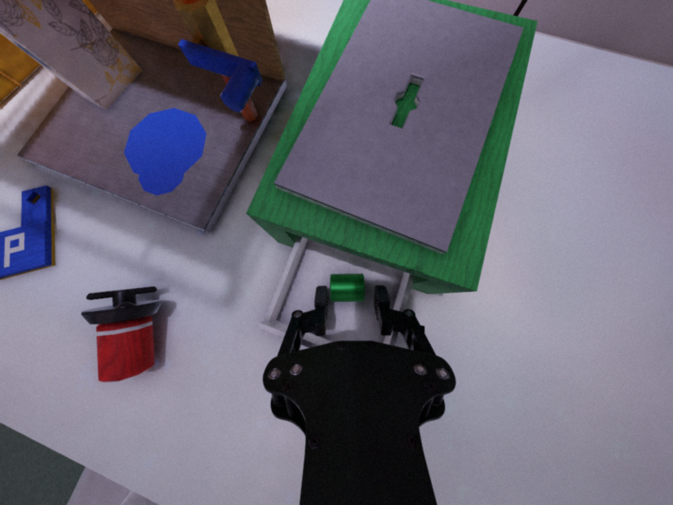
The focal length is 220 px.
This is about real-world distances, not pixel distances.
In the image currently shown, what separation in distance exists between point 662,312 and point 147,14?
55.5 centimetres

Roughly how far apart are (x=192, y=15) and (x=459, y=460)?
363mm

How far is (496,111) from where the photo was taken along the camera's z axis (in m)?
0.153

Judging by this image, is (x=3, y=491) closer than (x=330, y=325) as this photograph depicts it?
No

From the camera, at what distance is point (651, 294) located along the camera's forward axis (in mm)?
199

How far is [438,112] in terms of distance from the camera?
14.5 centimetres

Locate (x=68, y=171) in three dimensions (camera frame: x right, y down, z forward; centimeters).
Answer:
(-26.6, -8.0, 22.2)

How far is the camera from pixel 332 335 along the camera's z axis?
186 mm

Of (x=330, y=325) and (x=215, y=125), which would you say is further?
(x=215, y=125)

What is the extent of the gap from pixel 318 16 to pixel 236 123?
180 millimetres

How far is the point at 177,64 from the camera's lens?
0.247 m

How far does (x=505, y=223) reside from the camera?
21.4 cm

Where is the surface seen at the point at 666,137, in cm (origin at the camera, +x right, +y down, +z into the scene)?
(33.9, -11.8, 23.0)

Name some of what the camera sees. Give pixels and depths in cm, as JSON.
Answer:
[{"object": "thin grey panel", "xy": [406, 41], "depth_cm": 15.7}, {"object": "red cylinder", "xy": [125, 315], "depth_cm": 16.6}, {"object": "sign", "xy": [36, 220], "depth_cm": 21.6}, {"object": "small green cylinder", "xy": [349, 288], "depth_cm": 17.2}]

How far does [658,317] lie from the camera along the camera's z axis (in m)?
0.195

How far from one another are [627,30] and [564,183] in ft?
0.613

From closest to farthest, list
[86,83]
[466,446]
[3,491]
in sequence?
[466,446] < [86,83] < [3,491]

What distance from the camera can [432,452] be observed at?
0.177m
